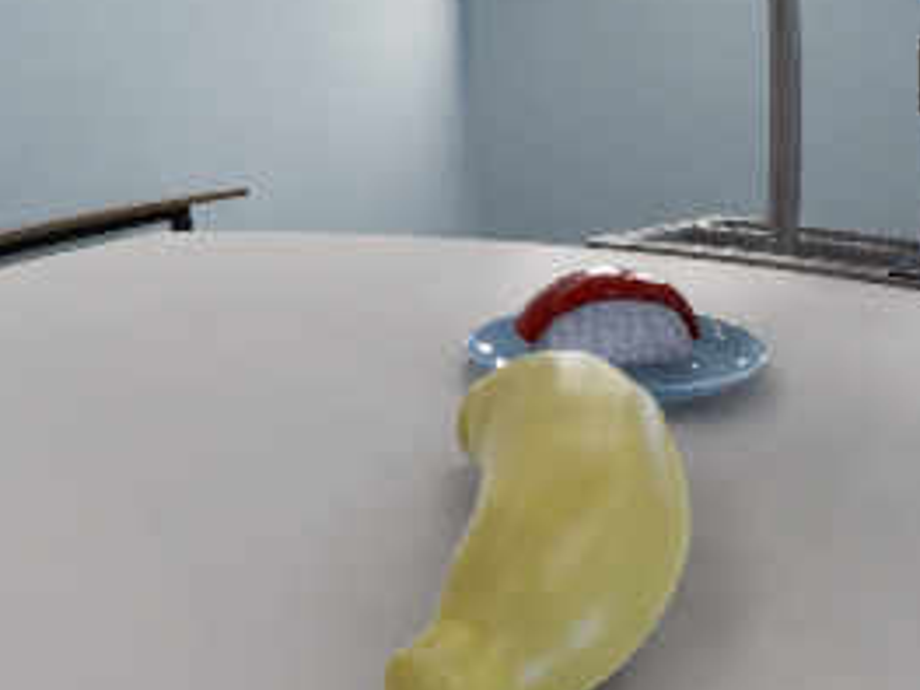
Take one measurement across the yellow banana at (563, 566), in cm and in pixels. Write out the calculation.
True size ≈ 2.6 cm
Edges: (462, 538), (671, 597)
Apparent size = √((671 − 462)² + (597 − 538)²) = 217 px
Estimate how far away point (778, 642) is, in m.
0.098
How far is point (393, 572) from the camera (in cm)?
12.1
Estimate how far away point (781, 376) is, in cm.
21.2
